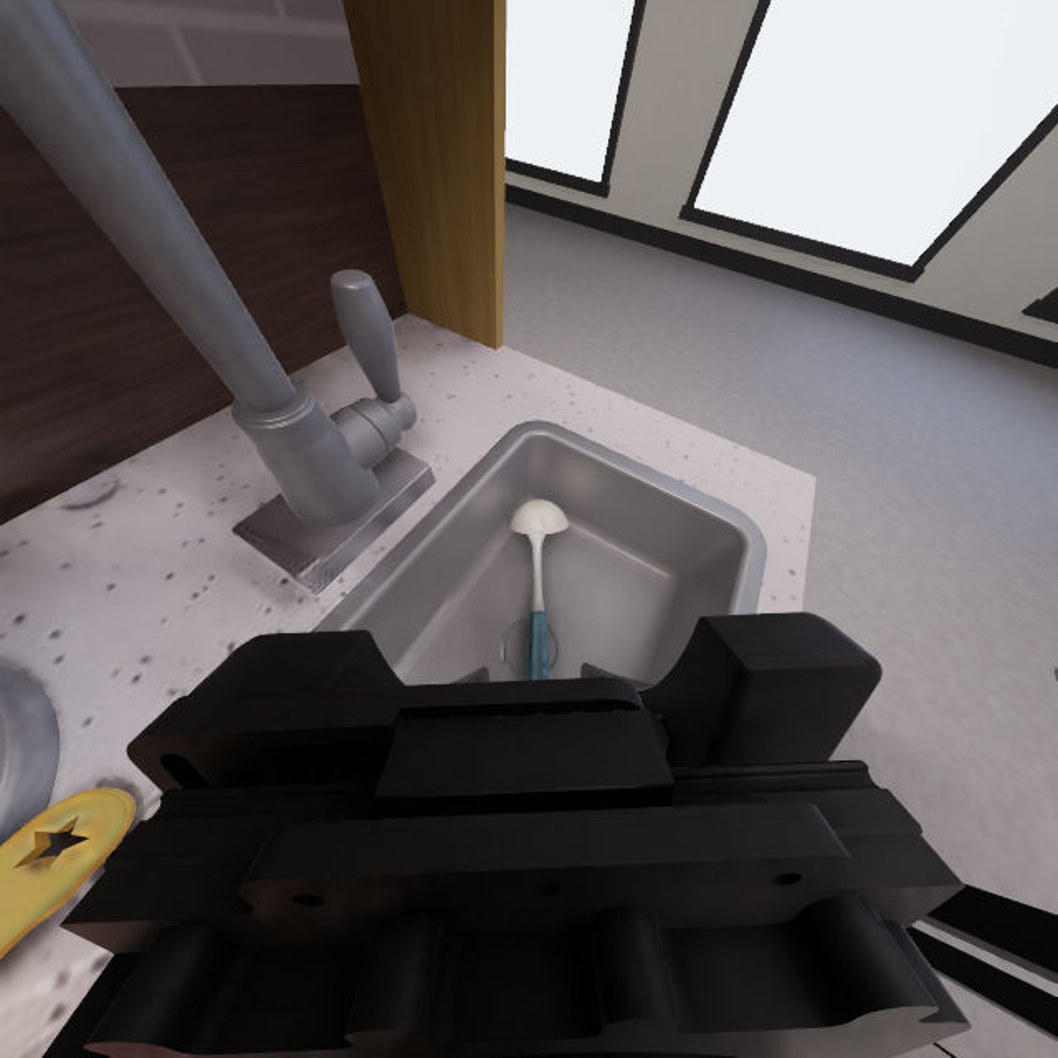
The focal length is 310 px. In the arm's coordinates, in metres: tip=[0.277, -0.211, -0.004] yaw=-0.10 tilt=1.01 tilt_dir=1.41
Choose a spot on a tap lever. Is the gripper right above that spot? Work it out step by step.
Tap lever: pixel (357, 329)
Where the gripper would land: (525, 686)
Gap right in the image ≈ -0.079 m
Gap up in the image ≈ 0.122 m
Image right, in the arm's axes = (cos(yaw), sin(yaw)) = (cos(-0.10), sin(-0.10)) = (0.995, -0.100)
Image up, in the arm's axes = (-sin(yaw), cos(yaw)) = (0.100, 0.995)
Move = gap right × image right + gap up × image up = -0.079 × (0.995, -0.100) + 0.122 × (0.100, 0.995) = (-0.066, 0.129) m
Goal = tip + move = (0.277, -0.211) + (-0.066, 0.129) = (0.211, -0.082) m
Distance to move = √((-0.066)² + 0.129²) = 0.145 m
Lined up (within 0.02 m)? 0.145 ≥ 0.02, so no
